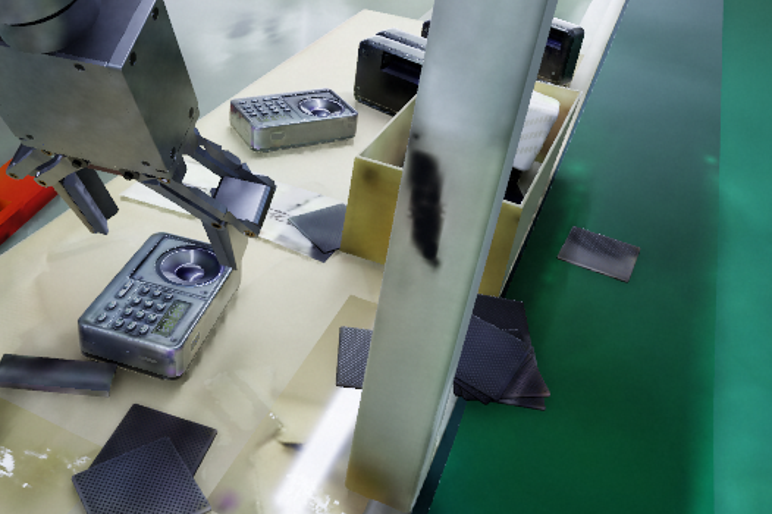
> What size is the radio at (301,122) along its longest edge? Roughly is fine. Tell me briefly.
Looks like 5in.
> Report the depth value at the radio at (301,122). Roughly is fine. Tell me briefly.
Approximately 28in.
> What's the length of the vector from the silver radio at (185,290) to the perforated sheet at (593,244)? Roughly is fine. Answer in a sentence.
I'd say 13in.
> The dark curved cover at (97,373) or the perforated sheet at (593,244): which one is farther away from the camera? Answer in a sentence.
That's the perforated sheet.
